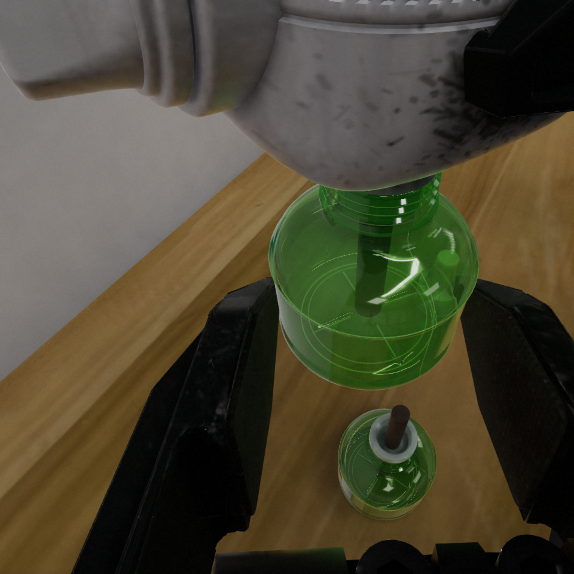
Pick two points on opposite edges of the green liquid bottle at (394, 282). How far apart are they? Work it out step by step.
Physical span ≈ 4.0 cm
Opposite edges: (276, 294), (478, 274)
Span in pixels = sqrt((478 - 276)^2 + (294 - 274)^2) = 203 px
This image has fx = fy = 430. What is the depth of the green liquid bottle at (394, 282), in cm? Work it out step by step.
Distance from the camera = focal length * physical span / span in pixels = 430 * 4.0 / 203 = 8.5 cm
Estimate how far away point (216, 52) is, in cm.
3.2
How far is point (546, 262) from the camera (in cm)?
31.1
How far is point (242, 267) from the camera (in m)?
0.300
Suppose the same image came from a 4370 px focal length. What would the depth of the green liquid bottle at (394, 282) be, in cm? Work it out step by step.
Distance from the camera = focal length * physical span / span in pixels = 4370 * 4.0 / 203 = 86.1 cm
